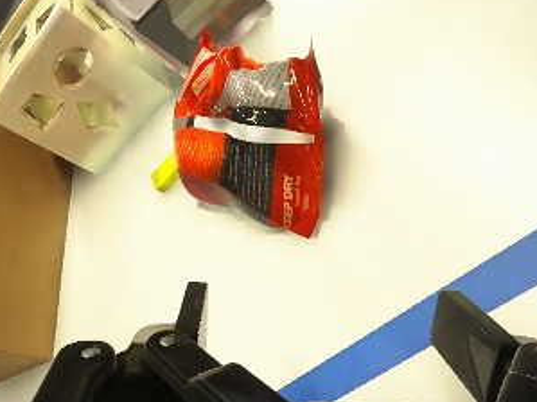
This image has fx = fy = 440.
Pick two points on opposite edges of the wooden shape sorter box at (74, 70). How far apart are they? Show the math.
True span ≈ 20.5 cm
Endpoints: (5, 25), (148, 119)
Apparent span = √((148 - 5)² + (119 - 25)²) = 171 px
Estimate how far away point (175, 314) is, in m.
0.371
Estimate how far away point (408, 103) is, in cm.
29.0
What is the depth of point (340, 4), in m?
0.363
